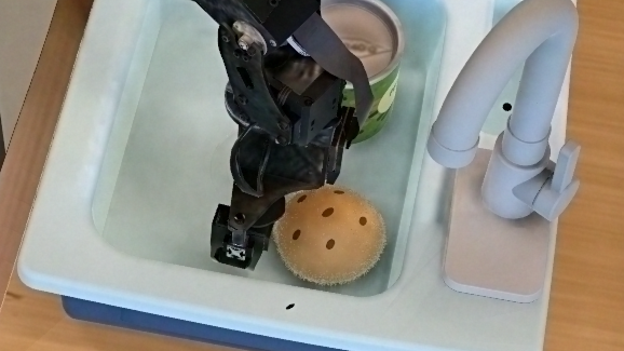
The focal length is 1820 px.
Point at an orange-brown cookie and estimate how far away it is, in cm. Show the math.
Location: (328, 231)
Opposite edges: (309, 281), (350, 189)
Size in the image = √((350 - 309)² + (281 - 189)²) = 101 px
Physical size ≈ 5.6 cm
Distance = focal length · physical size / size in the image = 1820 · 5.6 / 101 = 100.9 cm
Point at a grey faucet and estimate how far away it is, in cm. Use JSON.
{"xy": [540, 37], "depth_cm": 76.6}
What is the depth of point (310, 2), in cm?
82.6
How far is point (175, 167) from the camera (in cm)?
100.2
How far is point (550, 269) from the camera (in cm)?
90.9
